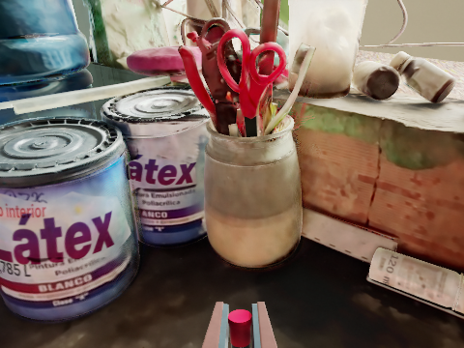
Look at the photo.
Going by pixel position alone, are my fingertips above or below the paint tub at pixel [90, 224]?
below
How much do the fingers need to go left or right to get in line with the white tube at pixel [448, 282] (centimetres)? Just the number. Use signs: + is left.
-23.6
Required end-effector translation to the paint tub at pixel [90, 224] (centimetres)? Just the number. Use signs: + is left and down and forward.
[+16.3, -1.3, +17.9]
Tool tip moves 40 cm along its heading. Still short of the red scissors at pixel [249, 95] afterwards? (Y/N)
N
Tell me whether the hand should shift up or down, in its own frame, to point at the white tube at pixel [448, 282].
down
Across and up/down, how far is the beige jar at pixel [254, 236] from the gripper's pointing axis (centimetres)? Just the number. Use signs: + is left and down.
[-1.7, +1.8]
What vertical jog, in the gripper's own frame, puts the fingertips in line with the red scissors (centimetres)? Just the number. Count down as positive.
-15.1
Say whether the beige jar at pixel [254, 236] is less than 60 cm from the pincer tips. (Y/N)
Y
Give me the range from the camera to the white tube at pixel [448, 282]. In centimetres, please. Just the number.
39.9
